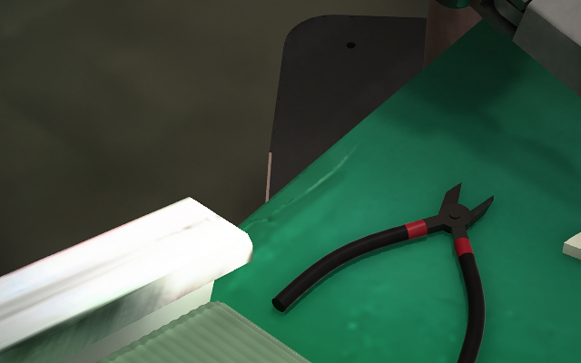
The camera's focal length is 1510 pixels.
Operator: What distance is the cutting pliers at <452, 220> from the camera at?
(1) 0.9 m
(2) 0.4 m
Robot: (1)
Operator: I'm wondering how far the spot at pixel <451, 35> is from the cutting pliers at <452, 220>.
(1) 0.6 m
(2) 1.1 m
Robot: (1)
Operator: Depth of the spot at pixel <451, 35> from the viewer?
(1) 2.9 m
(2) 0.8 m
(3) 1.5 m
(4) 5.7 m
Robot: (3)
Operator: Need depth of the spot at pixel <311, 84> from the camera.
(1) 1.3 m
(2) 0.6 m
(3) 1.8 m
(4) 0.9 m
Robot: (3)
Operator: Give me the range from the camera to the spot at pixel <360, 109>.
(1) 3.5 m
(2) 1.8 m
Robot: (2)
